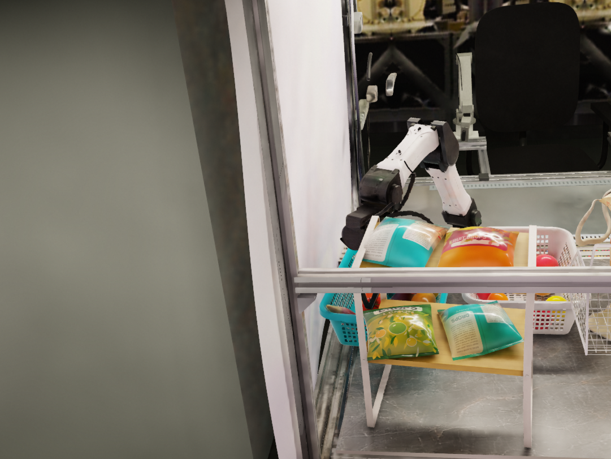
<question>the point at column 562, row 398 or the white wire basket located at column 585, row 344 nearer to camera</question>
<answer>Should be the white wire basket located at column 585, row 344.</answer>
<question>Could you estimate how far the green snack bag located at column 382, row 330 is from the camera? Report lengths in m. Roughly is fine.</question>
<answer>Depth: 1.3 m.</answer>
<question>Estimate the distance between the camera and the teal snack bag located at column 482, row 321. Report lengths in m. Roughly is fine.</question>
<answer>Depth: 1.3 m.</answer>
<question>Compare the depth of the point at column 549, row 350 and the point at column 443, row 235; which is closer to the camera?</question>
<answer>The point at column 443, row 235, I think.</answer>
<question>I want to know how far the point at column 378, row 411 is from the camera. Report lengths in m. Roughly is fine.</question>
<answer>1.4 m or so.</answer>
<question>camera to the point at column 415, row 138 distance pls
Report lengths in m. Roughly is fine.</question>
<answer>About 1.6 m from the camera.</answer>
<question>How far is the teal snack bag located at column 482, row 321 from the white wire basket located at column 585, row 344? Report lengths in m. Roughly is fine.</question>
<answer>Somewhere around 0.2 m.</answer>
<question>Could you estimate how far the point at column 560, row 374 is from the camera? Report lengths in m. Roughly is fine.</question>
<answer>The point at column 560, row 374 sits about 1.4 m away.</answer>
